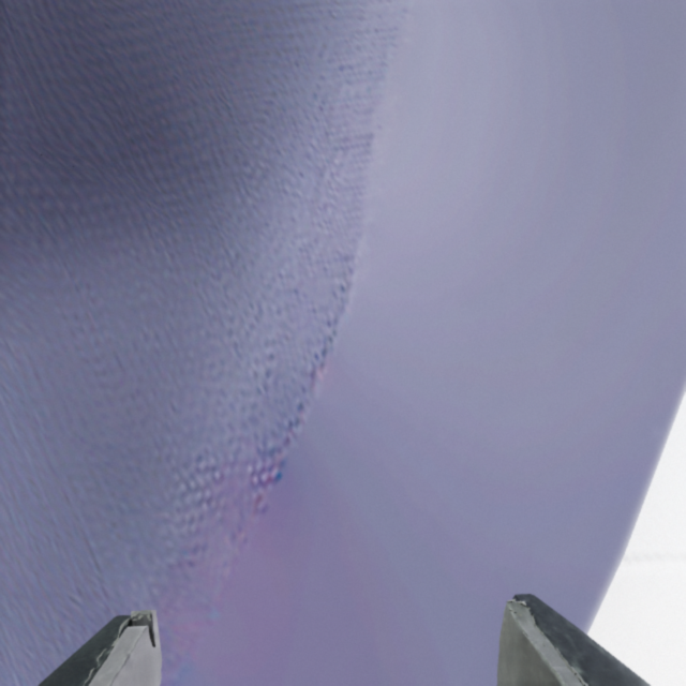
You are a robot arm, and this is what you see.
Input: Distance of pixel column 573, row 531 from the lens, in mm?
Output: Looks like 183 mm.
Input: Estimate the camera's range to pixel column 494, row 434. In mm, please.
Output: About 183 mm.
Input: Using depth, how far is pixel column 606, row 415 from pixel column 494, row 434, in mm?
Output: Roughly 29 mm in a straight line.
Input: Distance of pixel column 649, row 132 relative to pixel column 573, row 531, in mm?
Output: 106 mm or so.
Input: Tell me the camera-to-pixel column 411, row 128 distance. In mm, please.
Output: Close to 191 mm.
